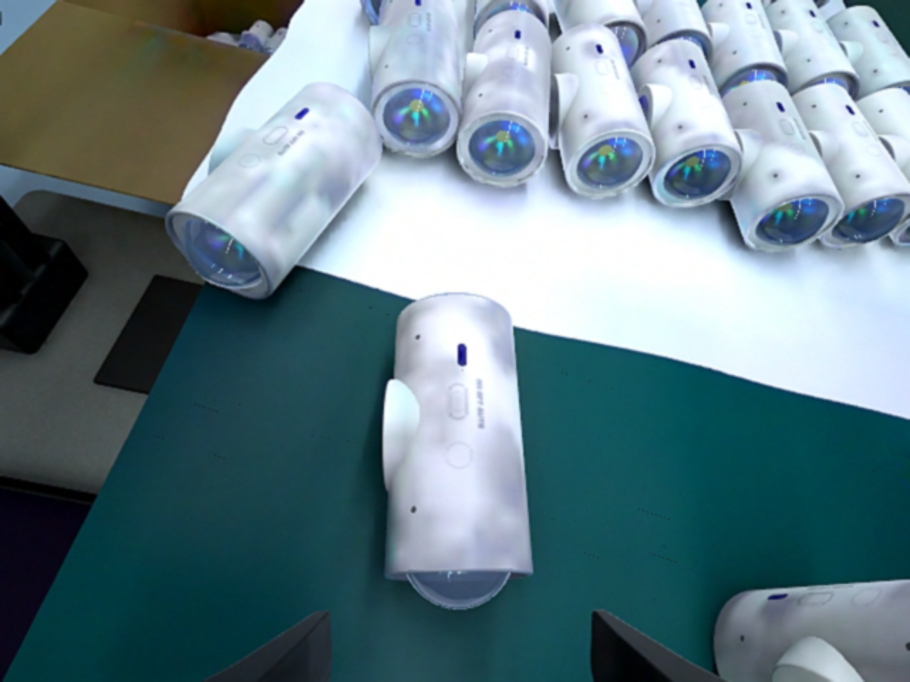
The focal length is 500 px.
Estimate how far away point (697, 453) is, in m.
0.226
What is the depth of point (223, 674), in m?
0.075
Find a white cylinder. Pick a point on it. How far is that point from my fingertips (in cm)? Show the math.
Where the fingertips would meet: at (461, 636), depth ≈ 11.1 cm
White cylinder: at (458, 414), depth ≈ 16.3 cm
Forward = object depth − fingertip depth = 16.3 − 11.1 = 5.2 cm
Right of the fingertips ≈ 0.0 cm
Down from the fingertips ≈ -4.2 cm
Distance = √(forward² + right² + down²) = √(5.2² + 0.0² + (-4.2)²) = 6.7 cm
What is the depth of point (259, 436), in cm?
19.5
